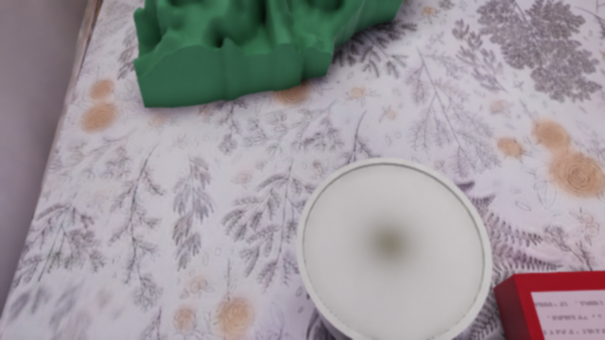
<question>i need the depth for pixel (546, 320)
Reply in plain English.</question>
<answer>Somewhere near 23.1 cm.</answer>
<question>When you look at this picture and think about how far things are from the camera, which would you say is nearer, pixel (451, 84) or pixel (454, 204)? Reply in plain English.</question>
<answer>Looks like pixel (454, 204).</answer>
<question>distance from pixel (578, 159) to pixel (535, 91)? Reply in plain English.</question>
<answer>7.8 cm or so.</answer>
<question>Looking at this photo, what's the depth of pixel (556, 259)? Reply in plain English.</question>
<answer>About 28.7 cm from the camera.</answer>
<question>I'd like to know which is nearer the camera: pixel (578, 159) or pixel (422, 330). Reply in plain English.</question>
<answer>Pixel (422, 330) is the nearer one.</answer>
<question>What distance is pixel (535, 91) from the camera at? Reply in plain English.</question>
<answer>The depth is 36.5 cm.</answer>
